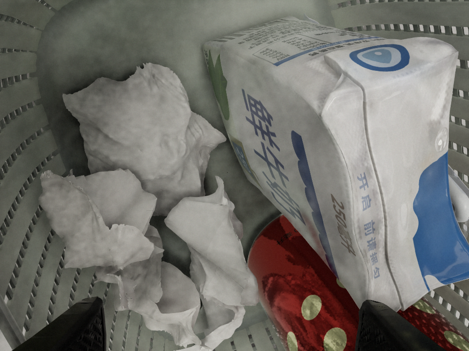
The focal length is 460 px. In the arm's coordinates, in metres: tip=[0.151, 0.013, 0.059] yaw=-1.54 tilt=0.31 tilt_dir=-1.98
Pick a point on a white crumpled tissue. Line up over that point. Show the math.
White crumpled tissue: at (111, 226)
Where the gripper would land: (187, 222)
Offset right in the picture ≈ -0.028 m
Offset up in the picture ≈ 0.005 m
Picture right, in the arm's axes = (cos(yaw), sin(yaw)) = (cos(-1.54), sin(-1.54)) = (0.031, -1.000)
Picture up, in the arm's axes = (-sin(yaw), cos(yaw)) = (1.000, 0.031)
Move = offset right × picture right + offset up × picture up = -0.028 × (0.031, -1.000) + 0.005 × (1.000, 0.031) = (0.004, 0.028) m
Goal = tip + move = (0.151, 0.013) + (0.004, 0.028) = (0.155, 0.041) m
Distance to move = √(0.004² + 0.028²) = 0.028 m
Lined up before the move (within 0.02 m)? 0.028 ≥ 0.02, so no
